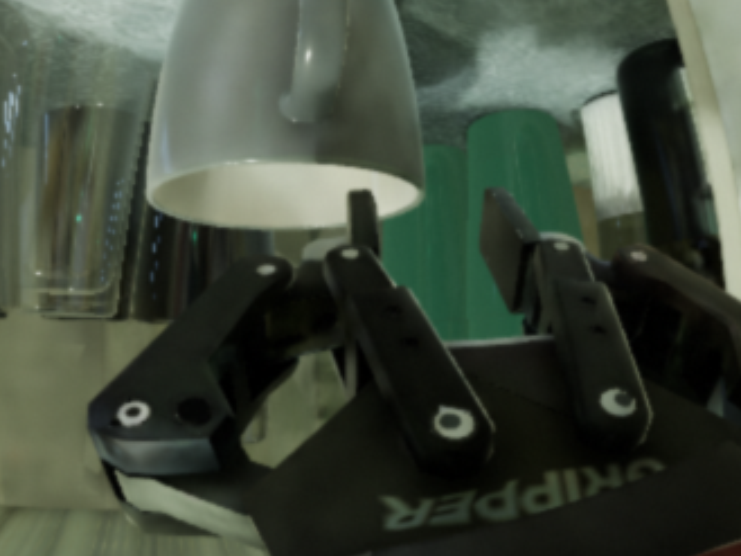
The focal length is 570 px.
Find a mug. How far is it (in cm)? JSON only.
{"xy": [255, 7], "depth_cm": 16.7}
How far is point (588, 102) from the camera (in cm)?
34.6
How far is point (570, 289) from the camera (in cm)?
10.3
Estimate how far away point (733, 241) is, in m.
0.184
